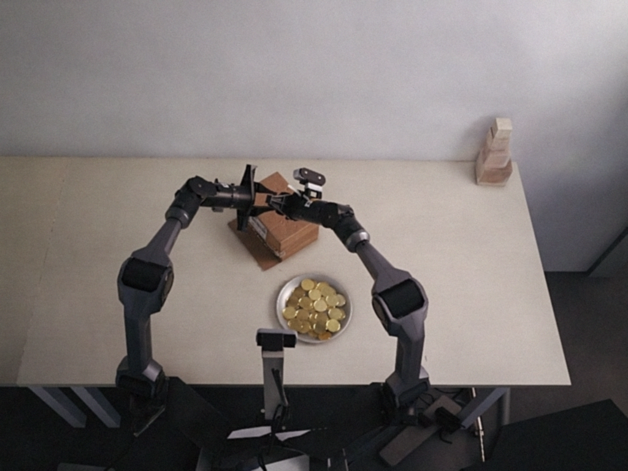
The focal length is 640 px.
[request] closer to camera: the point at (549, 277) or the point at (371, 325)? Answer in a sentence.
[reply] I'd say the point at (371, 325).
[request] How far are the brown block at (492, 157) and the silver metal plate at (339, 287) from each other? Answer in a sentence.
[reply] They're about 0.58m apart.
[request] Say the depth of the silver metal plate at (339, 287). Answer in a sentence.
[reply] That's 1.73m.
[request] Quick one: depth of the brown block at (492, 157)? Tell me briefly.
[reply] Looks like 1.82m.
